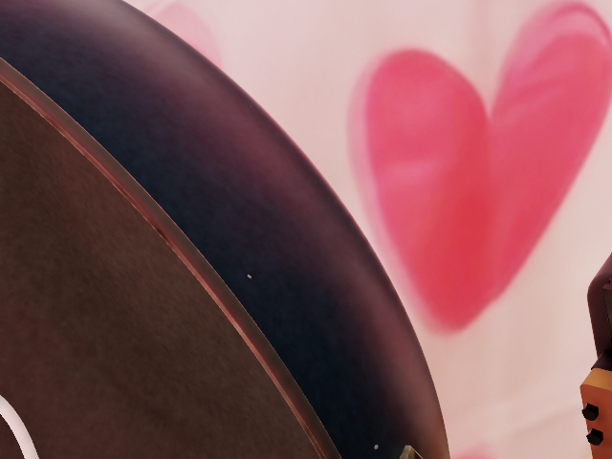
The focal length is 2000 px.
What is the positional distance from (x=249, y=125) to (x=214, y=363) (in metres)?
0.179

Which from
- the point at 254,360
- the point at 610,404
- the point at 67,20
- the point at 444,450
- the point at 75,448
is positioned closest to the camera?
the point at 610,404

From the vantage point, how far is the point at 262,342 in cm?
46.5

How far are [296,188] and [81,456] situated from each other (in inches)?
9.87

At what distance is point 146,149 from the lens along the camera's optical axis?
47.6 cm

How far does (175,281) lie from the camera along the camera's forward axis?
2.154ft

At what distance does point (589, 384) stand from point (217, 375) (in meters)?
0.231

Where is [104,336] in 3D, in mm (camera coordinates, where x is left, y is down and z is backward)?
(72, 38, -712)

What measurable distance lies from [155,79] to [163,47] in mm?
20

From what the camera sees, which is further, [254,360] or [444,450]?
[254,360]

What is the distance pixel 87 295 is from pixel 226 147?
0.226m

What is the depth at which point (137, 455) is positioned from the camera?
718 millimetres

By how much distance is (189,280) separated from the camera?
2.129 ft

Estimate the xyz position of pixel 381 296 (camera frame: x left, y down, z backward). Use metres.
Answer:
(-0.019, 0.017, -0.518)

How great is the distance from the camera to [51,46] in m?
0.489

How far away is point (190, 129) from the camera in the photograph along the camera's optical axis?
49.0 centimetres

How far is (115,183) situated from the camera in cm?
46.4

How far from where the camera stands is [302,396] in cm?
46.9

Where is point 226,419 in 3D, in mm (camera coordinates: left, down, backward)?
(28, 66, -692)

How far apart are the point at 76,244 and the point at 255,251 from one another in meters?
0.223

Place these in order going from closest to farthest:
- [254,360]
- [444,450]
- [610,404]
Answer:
[610,404] < [444,450] < [254,360]

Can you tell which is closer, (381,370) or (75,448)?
(381,370)

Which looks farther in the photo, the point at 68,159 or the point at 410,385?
the point at 68,159
